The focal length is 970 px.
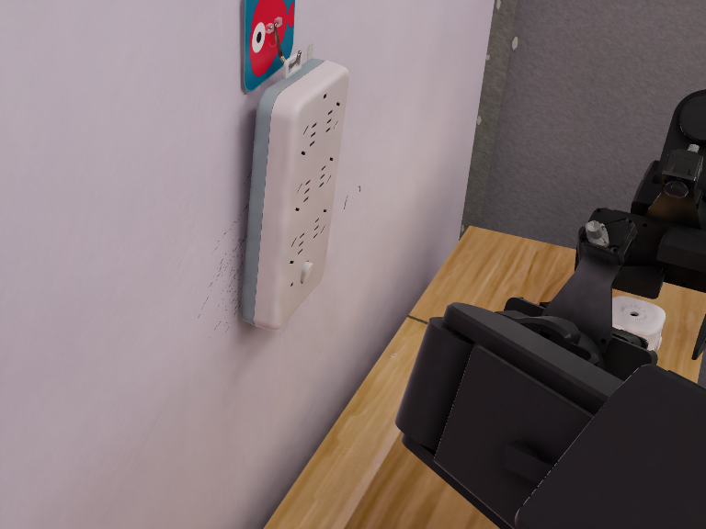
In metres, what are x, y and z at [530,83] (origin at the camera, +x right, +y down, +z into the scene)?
(0.240, -0.245, 1.311)

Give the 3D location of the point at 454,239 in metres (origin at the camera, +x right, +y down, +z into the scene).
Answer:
(0.149, -0.037, 1.429)

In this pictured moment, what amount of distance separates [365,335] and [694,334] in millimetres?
351

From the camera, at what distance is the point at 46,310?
1.484 feet

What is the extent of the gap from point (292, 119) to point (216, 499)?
30.9cm

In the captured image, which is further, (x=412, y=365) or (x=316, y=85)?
(x=412, y=365)

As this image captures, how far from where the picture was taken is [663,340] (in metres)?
1.025

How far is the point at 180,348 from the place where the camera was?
0.605 metres

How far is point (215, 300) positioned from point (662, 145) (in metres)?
0.840

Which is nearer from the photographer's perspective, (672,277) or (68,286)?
(68,286)

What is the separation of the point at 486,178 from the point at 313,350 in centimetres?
60.5

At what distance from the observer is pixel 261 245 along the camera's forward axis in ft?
2.099

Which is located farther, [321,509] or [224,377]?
[321,509]

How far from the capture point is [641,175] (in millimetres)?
1319

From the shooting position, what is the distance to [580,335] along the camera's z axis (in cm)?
58.1

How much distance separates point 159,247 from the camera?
0.545 meters

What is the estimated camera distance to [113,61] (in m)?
0.454
